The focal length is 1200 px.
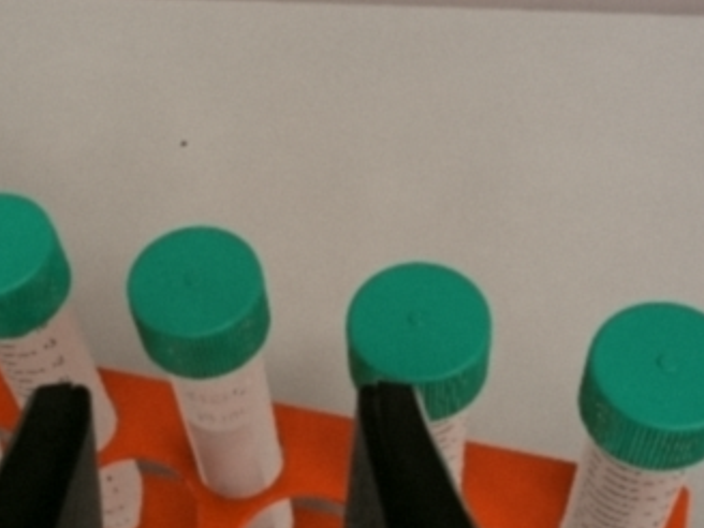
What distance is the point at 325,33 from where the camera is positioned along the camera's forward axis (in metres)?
0.394

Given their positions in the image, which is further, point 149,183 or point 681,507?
point 149,183

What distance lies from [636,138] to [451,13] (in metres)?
0.075

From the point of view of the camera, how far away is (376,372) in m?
0.181

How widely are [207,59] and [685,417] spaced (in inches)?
9.92

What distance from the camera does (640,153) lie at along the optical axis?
35.9 centimetres

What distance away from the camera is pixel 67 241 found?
349 mm

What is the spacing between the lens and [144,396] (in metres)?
0.251

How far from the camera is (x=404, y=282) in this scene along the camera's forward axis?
18.9cm

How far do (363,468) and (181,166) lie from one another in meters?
0.253

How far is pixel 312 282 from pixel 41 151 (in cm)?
10.0

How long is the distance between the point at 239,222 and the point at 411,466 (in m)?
0.240

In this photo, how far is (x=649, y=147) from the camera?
14.19 inches

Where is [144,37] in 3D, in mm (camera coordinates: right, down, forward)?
(-69, -75, 398)

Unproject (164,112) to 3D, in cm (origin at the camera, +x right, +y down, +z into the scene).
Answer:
(-5.9, -4.8, 37.7)

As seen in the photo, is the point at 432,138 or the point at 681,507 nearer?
the point at 681,507

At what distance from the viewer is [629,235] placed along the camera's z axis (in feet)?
1.123

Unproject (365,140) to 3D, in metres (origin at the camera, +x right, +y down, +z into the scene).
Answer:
(0.004, -0.037, 0.367)

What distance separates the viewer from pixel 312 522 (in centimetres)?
28.6

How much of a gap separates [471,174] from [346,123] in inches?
1.67
